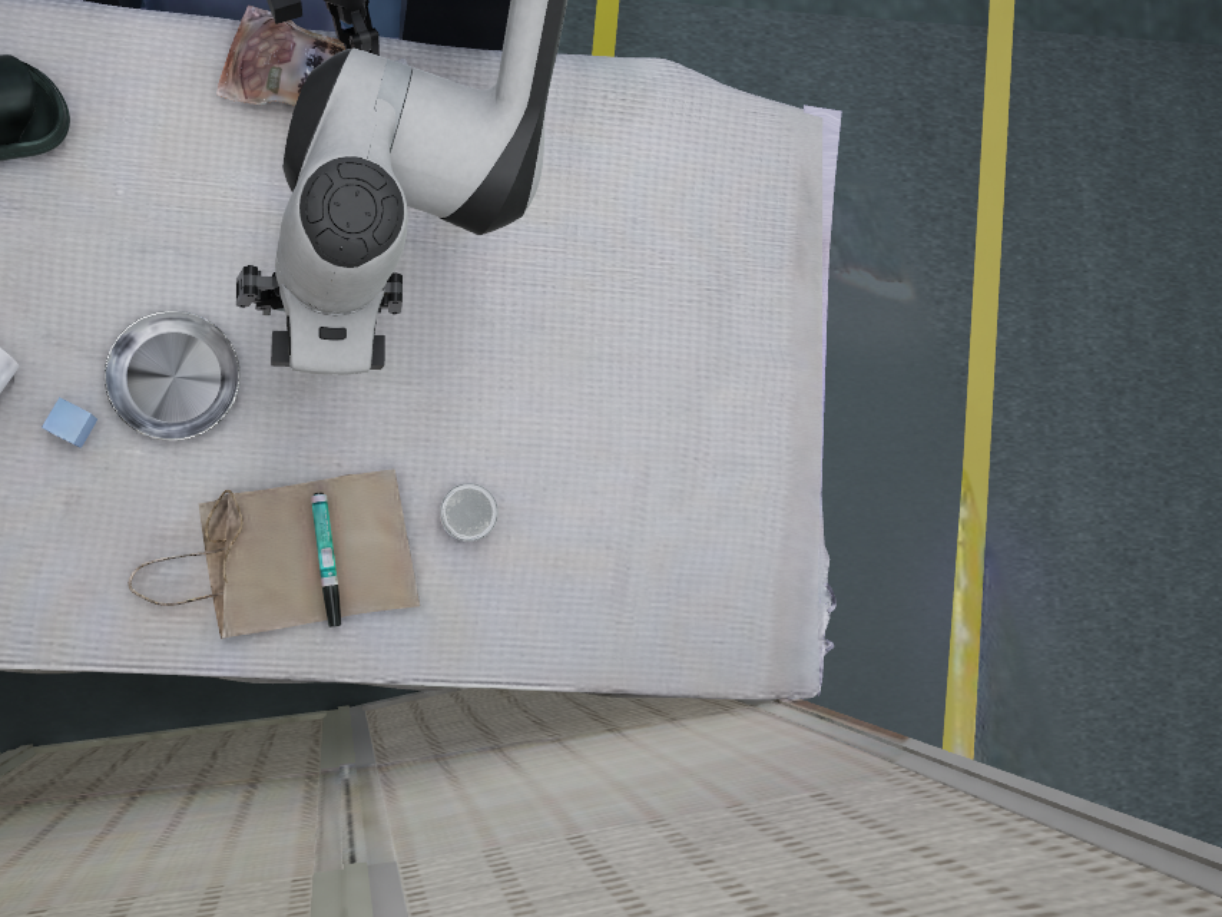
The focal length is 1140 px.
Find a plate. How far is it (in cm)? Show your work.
Position in the image: (181, 387)
Endpoints: (124, 328), (219, 422)
Apparent span = sqrt((219 - 124)^2 + (422 - 328)^2) = 134 px
Real span ≈ 13.8 cm
Depth = focal length * real span / apparent span = 1140 * 13.8 / 134 = 117.4 cm
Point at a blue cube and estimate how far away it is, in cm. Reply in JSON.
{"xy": [75, 423], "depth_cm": 114.1}
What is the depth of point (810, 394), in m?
1.295
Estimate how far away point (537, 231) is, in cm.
127.4
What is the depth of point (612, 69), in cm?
131.0
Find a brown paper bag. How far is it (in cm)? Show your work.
Position in the image: (261, 535)
Endpoints: (256, 490), (279, 628)
Apparent span = sqrt((279 - 256)^2 + (628 - 490)^2) = 140 px
Real span ≈ 14.5 cm
Depth = focal length * real span / apparent span = 1140 * 14.5 / 140 = 118.1 cm
